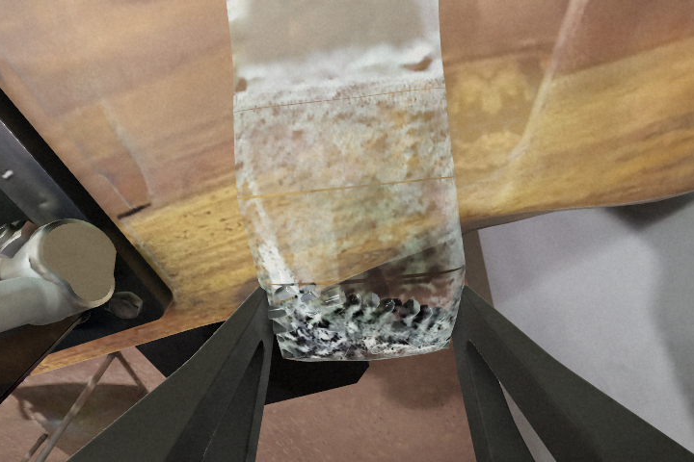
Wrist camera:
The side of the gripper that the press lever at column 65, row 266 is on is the left.
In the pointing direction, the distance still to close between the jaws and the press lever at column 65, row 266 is 1.6 cm.
